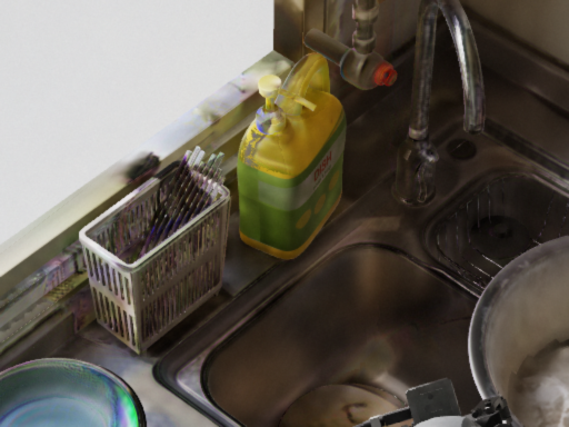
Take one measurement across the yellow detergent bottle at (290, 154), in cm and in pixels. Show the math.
True size ~ 24.3 cm
Edges: (284, 258), (297, 62)
Apparent size = sqrt((297 - 284)**2 + (258 - 62)**2) = 196 px
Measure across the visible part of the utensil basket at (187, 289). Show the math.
True size ~ 20.9 cm
Edges: (94, 306), (232, 196)
Apparent size = sqrt((232 - 94)**2 + (306 - 196)**2) = 176 px
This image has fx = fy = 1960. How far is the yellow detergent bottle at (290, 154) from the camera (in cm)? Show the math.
Distance from the camera = focal length * true size / apparent size = 1960 * 24.3 / 196 = 243.0 cm
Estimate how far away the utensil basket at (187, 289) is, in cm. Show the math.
Distance from the camera = focal length * true size / apparent size = 1960 * 20.9 / 176 = 232.8 cm
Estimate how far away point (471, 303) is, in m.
2.335
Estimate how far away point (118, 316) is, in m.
2.226
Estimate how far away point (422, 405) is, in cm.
173.0
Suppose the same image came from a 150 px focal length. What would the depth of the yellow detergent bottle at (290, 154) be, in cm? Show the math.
Distance from the camera = focal length * true size / apparent size = 150 * 24.3 / 196 = 18.6 cm
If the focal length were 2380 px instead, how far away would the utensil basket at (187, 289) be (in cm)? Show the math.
Distance from the camera = focal length * true size / apparent size = 2380 * 20.9 / 176 = 282.6 cm
